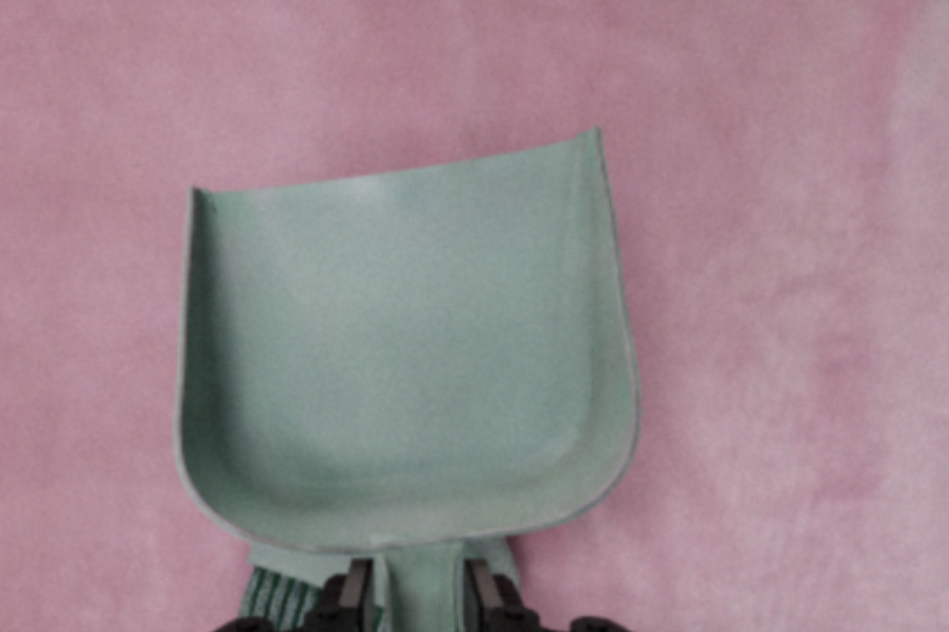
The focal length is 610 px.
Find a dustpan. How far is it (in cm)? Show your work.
Location: (450, 320)
Opposite edges: (175, 462), (640, 390)
Size in the image = √((640 − 175)² + (462 − 390)²) = 471 px
True size ≈ 14.4 cm
Distance from the camera = focal length × true size ÷ size in the image = 610 × 14.4 ÷ 471 = 18.6 cm
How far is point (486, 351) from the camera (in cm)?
20.7
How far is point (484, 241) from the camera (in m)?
0.205
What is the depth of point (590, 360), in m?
0.204
